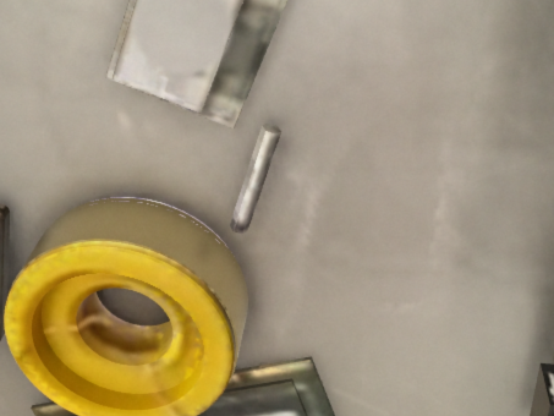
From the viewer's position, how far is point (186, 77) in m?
0.143

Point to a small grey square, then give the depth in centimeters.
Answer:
(184, 4), 13.7 centimeters

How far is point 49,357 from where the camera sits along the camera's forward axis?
6.46 inches

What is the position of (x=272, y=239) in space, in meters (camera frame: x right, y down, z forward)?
(-0.001, 0.006, 0.162)

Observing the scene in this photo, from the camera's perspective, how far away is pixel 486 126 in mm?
145

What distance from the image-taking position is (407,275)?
163 millimetres

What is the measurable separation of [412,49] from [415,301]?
0.052m

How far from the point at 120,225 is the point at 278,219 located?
30 mm

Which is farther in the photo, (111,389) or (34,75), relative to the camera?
(111,389)

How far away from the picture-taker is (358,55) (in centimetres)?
14.1

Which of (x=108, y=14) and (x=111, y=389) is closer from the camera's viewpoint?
(x=108, y=14)

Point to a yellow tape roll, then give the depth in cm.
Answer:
[75, 372], 16.8 cm

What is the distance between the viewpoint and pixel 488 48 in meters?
0.138

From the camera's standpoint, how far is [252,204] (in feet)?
0.508

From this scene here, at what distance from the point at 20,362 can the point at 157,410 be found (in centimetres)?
2.8

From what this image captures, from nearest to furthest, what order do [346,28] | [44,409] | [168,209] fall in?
[346,28] < [168,209] < [44,409]

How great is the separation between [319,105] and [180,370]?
0.193 ft

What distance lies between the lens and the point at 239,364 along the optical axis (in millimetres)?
180

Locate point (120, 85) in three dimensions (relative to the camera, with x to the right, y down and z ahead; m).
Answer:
(-0.028, -0.022, 0.148)
